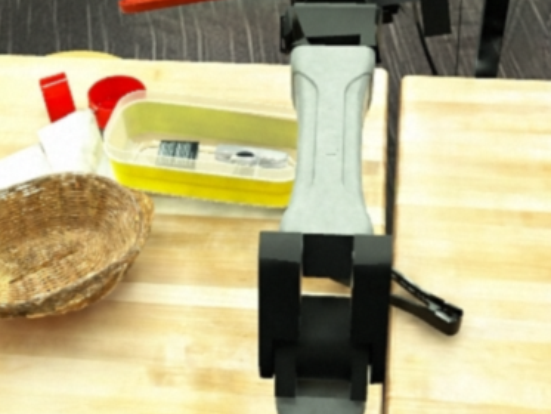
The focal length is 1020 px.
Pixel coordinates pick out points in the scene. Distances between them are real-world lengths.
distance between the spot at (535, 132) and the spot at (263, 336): 65 centimetres
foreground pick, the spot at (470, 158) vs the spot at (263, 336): the spot at (263, 336)
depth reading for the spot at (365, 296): 69 centimetres
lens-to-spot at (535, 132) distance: 125 centimetres
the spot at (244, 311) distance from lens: 106 centimetres
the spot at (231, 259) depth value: 111 centimetres
